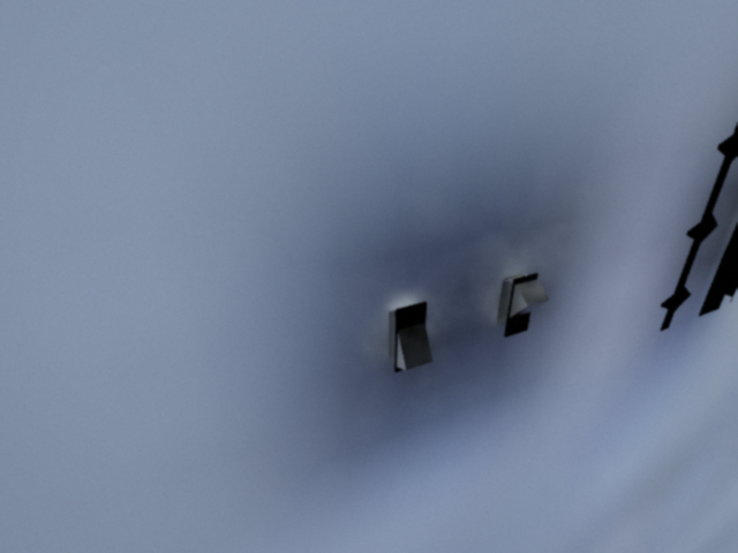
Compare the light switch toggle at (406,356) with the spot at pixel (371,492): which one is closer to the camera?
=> The light switch toggle at (406,356).
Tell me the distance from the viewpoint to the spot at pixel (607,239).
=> 0.161 metres.
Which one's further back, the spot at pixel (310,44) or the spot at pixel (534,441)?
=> The spot at pixel (534,441).
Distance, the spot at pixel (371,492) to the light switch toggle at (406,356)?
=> 0.074 metres.
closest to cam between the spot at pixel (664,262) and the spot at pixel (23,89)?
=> The spot at pixel (23,89).
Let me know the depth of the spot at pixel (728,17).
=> 0.139 metres.
